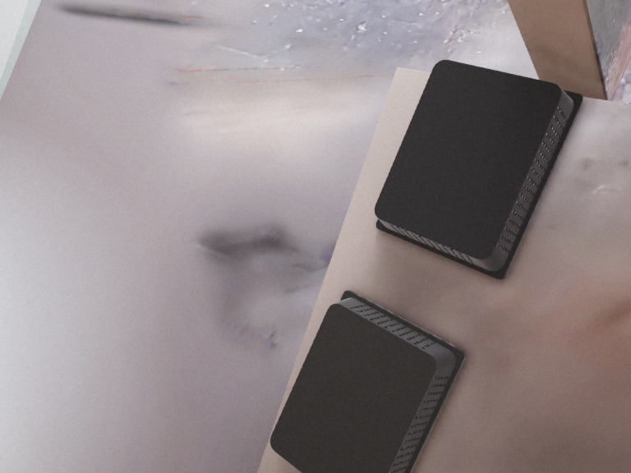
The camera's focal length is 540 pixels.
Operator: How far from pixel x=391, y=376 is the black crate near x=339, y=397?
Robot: About 5 inches
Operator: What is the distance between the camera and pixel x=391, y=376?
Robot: About 41 inches
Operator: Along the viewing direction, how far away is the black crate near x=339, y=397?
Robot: About 43 inches
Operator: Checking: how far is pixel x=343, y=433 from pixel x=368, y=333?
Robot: About 8 inches
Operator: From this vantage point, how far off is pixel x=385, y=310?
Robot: About 46 inches
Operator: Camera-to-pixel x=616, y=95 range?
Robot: About 44 inches
